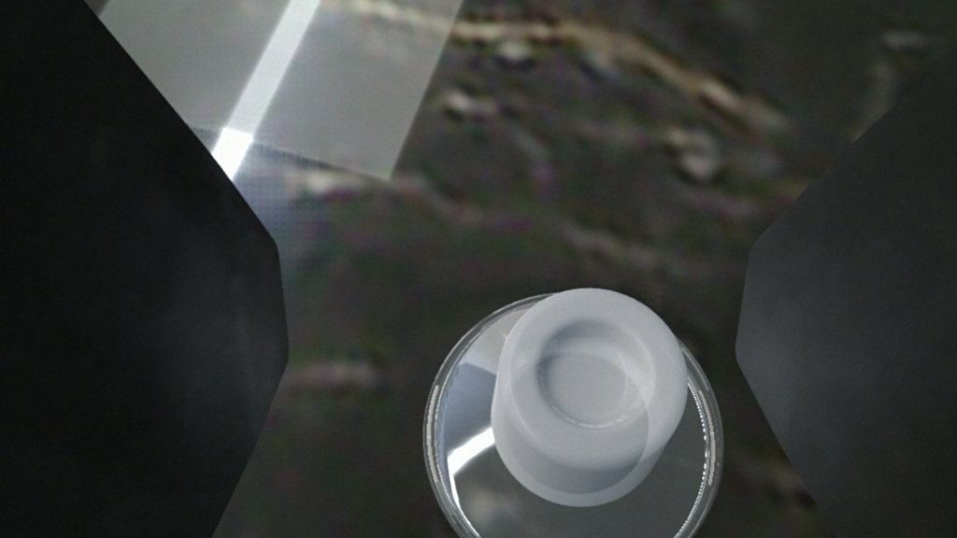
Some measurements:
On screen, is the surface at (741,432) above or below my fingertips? Below
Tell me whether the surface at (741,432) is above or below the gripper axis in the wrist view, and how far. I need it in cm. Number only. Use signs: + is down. 3.3
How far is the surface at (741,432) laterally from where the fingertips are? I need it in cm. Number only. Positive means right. 3.2
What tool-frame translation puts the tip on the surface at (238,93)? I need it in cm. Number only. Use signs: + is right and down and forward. -4.1, -0.2, 6.6
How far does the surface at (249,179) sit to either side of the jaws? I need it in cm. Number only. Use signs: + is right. -3.8
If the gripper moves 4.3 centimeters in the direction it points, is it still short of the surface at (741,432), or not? No
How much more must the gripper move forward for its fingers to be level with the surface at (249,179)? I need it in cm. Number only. 5.4
